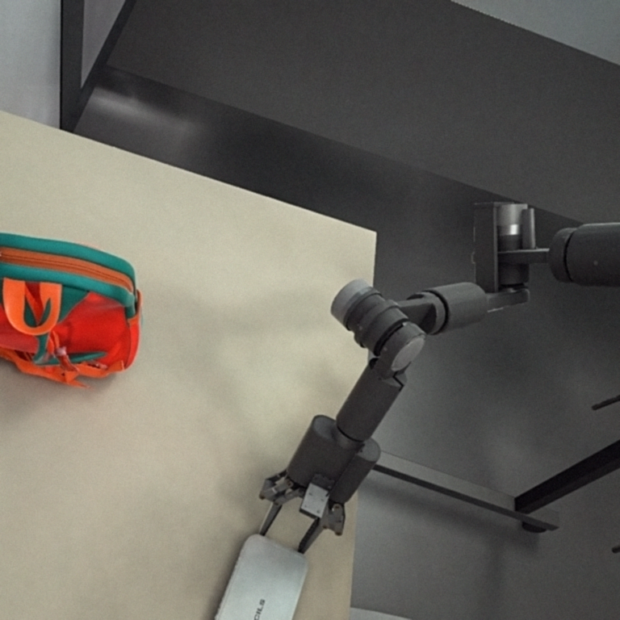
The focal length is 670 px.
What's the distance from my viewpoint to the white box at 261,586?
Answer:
845 mm
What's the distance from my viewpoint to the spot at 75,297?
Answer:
761 mm
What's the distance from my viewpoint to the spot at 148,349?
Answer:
1002 mm
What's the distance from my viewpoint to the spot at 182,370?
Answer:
1002 mm
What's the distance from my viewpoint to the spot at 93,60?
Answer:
2233 mm
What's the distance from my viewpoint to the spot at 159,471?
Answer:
912 mm
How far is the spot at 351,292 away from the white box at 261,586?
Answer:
393 mm
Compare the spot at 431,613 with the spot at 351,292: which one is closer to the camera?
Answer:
the spot at 351,292
